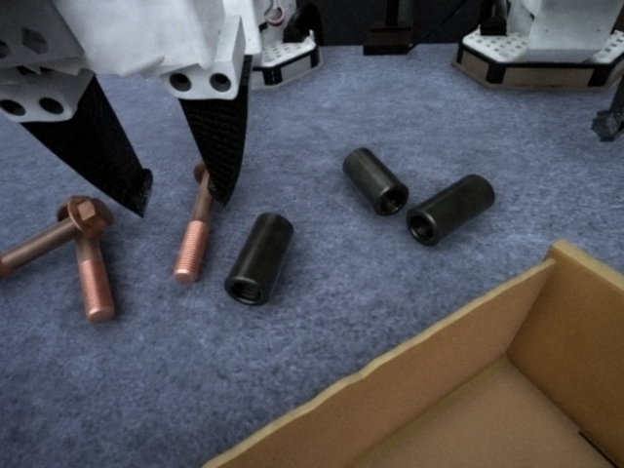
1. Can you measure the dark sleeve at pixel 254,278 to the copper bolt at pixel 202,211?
56 mm
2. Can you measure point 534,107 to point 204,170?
209 mm
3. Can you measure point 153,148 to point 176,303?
139 mm
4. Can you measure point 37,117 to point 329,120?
171 mm
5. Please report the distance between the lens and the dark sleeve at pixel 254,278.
124 mm
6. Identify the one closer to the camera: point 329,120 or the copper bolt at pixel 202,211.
the copper bolt at pixel 202,211
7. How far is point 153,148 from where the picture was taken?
237 mm
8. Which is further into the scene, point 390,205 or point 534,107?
point 534,107
